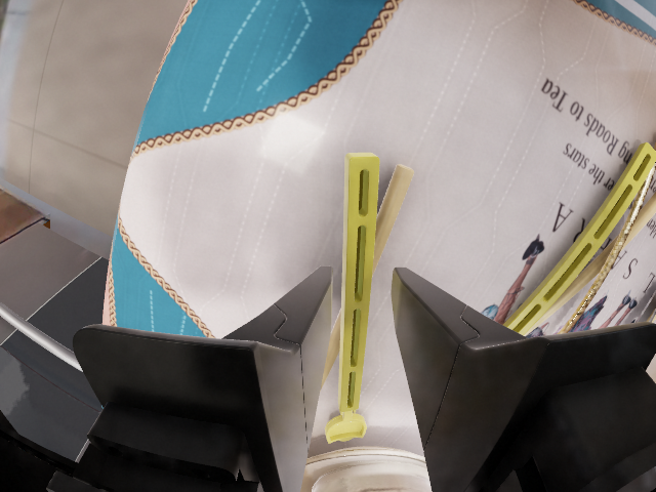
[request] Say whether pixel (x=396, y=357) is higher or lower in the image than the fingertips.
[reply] Lower
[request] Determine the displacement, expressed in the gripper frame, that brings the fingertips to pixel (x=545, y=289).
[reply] 8.2 cm right, then 1.1 cm down, then 1.1 cm forward
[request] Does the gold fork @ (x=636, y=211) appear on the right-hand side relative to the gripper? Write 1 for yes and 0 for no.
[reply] 1
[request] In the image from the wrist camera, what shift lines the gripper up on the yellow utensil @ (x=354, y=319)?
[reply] 0.1 cm left, then 2.3 cm down
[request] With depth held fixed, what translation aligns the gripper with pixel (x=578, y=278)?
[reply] 10.6 cm right, then 1.0 cm down
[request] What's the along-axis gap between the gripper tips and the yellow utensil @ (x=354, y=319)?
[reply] Approximately 1.1 cm
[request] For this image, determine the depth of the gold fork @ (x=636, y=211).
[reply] Approximately 10.5 cm
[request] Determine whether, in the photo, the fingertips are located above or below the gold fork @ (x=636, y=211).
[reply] Below
